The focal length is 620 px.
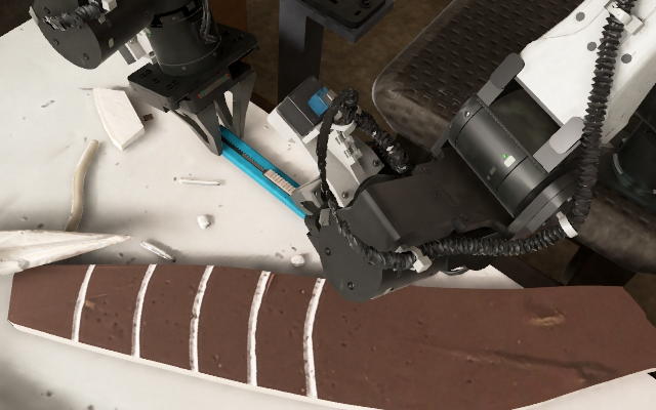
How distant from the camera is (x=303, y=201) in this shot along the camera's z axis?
0.552 m

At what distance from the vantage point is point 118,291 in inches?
19.74

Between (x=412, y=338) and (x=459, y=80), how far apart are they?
1.055 feet

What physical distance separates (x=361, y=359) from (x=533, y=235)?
826 millimetres

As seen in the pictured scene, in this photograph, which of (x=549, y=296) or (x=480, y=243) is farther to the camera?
(x=549, y=296)

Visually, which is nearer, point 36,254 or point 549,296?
point 36,254

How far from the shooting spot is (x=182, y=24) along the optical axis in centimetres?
48.4

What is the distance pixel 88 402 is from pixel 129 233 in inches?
5.80

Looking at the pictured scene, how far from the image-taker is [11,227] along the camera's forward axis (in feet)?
1.775

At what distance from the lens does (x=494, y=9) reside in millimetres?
759

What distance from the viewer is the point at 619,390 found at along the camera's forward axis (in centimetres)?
50.8

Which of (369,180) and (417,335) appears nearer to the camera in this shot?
(369,180)

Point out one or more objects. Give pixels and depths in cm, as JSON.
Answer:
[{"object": "white offcut block", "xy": [119, 124], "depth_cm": 59.7}, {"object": "beige curved strip", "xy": [78, 196], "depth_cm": 55.2}, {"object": "blue utility knife", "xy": [283, 190], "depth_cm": 57.1}, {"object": "white palm leaves", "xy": [29, 254], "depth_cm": 49.1}]

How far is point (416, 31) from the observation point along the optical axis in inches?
59.10

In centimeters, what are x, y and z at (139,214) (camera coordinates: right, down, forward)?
(-16.9, 0.9, 55.8)

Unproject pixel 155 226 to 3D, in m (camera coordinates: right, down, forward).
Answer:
(-0.154, 0.019, 0.553)

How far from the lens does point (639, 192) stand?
61.0cm

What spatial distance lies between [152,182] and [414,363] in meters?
0.288
